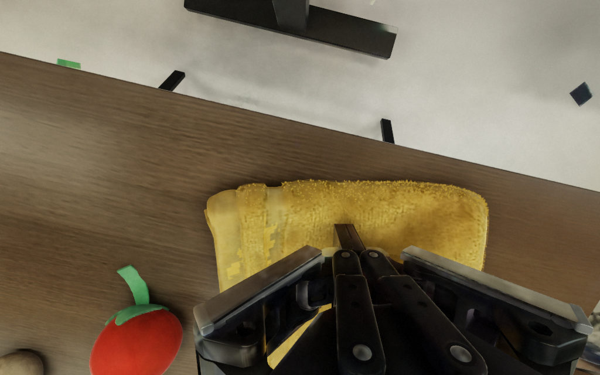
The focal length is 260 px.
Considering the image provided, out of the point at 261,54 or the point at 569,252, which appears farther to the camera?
the point at 261,54

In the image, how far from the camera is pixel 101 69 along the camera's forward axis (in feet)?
2.644

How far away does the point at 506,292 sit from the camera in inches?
3.56

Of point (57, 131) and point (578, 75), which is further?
point (578, 75)

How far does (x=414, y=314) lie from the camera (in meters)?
0.080

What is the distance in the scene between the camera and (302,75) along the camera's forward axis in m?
0.811

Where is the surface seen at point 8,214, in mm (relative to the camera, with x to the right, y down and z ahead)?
(-203, 19, 179)

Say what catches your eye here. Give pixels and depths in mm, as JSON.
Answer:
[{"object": "red tomato", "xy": [153, 343], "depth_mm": 165}]

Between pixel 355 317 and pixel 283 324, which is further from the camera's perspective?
pixel 283 324

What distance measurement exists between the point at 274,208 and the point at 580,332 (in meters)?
0.132

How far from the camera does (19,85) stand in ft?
0.515

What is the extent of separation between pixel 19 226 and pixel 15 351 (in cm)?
11.6

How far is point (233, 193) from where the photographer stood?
0.165 meters

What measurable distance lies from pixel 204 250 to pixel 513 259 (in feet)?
0.754

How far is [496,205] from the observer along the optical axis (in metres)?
0.181

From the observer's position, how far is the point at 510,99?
0.831m

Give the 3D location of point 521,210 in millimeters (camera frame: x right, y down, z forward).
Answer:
(157, 16, 182)

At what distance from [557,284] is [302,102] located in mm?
749
